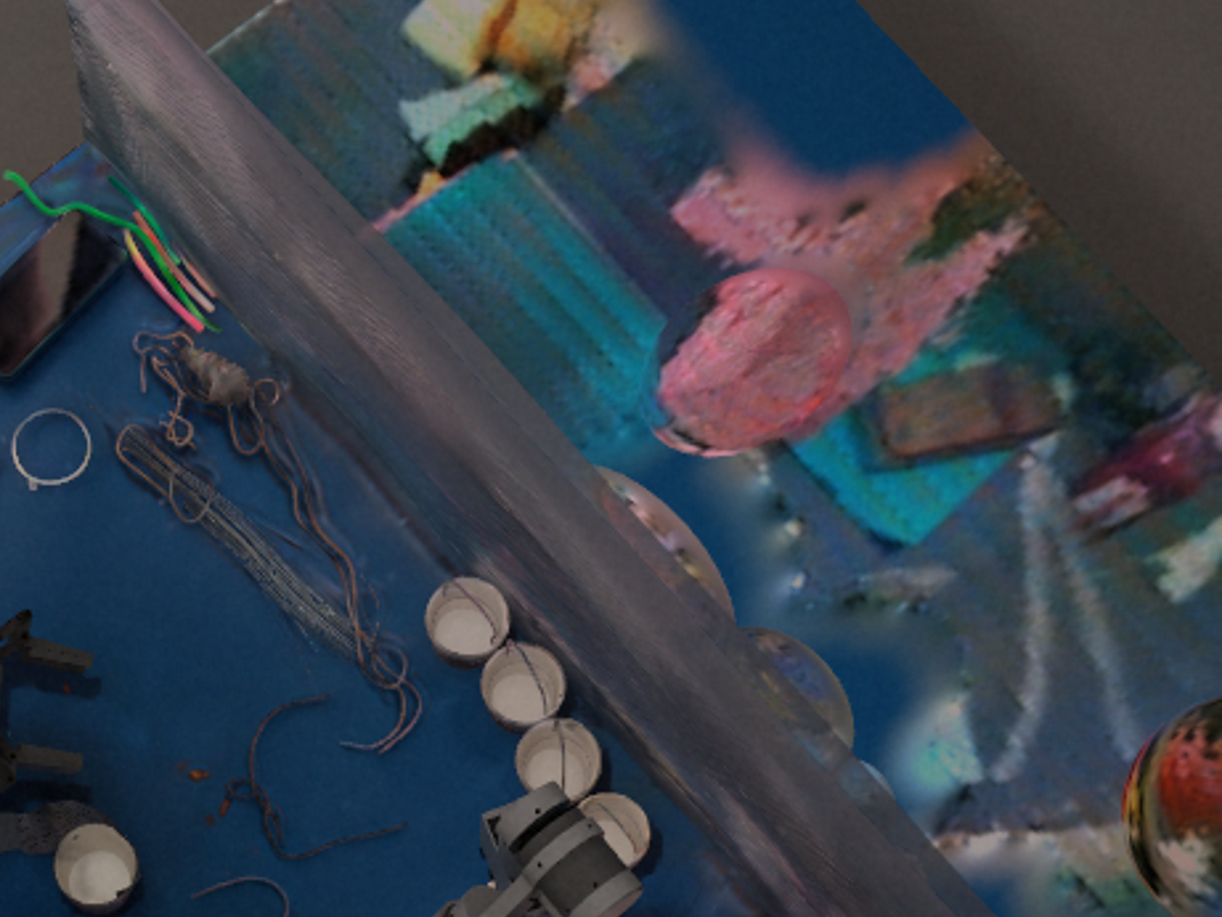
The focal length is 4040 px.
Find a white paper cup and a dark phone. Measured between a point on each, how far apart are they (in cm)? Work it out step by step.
White paper cup: at (110, 867), depth ≈ 354.5 cm
Dark phone: at (88, 263), depth ≈ 372.9 cm
Offset in the image plane ≈ 53.8 cm
Depth offset = 372.9 - 354.5 = 18.4 cm
Total distance = √(offset in the image plane² + depth offset²) = √(53.8² + 18.4²) = 56.9 cm
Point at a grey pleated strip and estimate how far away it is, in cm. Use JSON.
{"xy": [30, 836], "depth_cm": 355.2}
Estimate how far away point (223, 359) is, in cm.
367.4
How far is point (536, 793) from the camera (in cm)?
292.5
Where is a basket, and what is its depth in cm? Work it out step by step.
Location: (520, 687)
Opposite edges: (493, 716), (553, 656)
Span in the image = √((553 - 493)² + (716 - 656)²) = 85 px
Real span ≈ 7.7 cm
Depth = focal length × real span / span in the image = 4040 × 7.7 / 85 = 366.0 cm
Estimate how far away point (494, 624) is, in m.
3.590
